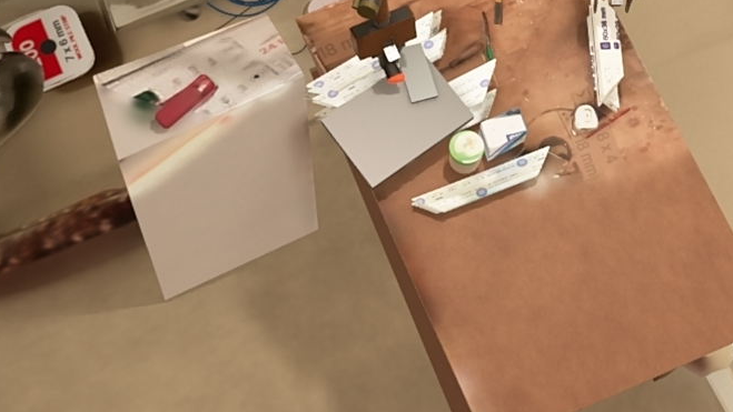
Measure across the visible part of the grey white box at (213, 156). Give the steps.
Real size ≈ 50.7 cm
Edge pixels: (126, 186), (308, 124)
Size in pixels = √((308 − 126)² + (186 − 124)²) = 192 px
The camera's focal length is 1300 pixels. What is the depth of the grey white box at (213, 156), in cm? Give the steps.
Distance = focal length × real size / size in pixels = 1300 × 50.7 / 192 = 343.3 cm
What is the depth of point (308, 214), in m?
3.92
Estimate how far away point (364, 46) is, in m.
3.12
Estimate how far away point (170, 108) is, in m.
3.28
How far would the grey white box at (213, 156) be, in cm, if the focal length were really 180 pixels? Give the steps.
Distance = focal length × real size / size in pixels = 180 × 50.7 / 192 = 47.5 cm
